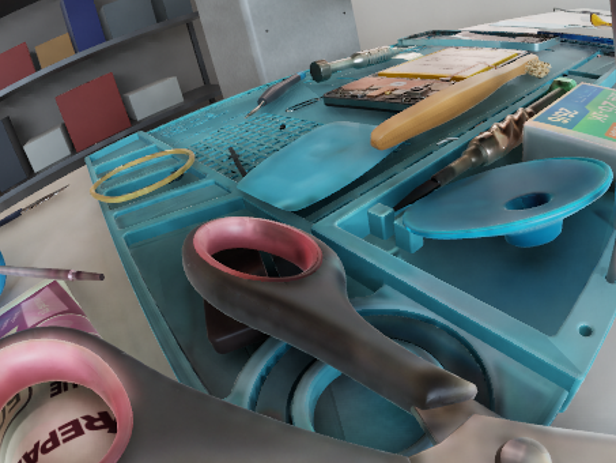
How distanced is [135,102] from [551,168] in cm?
186.1

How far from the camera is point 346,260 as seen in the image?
0.278 feet

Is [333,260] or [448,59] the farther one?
[448,59]

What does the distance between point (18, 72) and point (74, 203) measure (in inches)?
65.30

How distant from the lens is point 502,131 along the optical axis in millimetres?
110

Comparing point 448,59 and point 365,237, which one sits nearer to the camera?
point 365,237

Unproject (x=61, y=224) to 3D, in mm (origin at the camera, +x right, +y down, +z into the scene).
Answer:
(-127, -3, 166)

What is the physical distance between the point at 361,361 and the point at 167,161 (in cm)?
16.6

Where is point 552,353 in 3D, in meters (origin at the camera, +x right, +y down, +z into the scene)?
(0.038, 0.019, 0.047)

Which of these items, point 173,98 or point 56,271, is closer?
point 56,271

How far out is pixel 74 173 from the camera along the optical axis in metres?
0.24

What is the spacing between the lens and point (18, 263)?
0.462ft

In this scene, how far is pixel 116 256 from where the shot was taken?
0.12m

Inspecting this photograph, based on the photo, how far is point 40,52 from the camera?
122.1cm

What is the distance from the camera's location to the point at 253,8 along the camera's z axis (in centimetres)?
40.8

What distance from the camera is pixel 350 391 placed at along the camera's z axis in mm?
62

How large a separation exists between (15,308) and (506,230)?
142mm
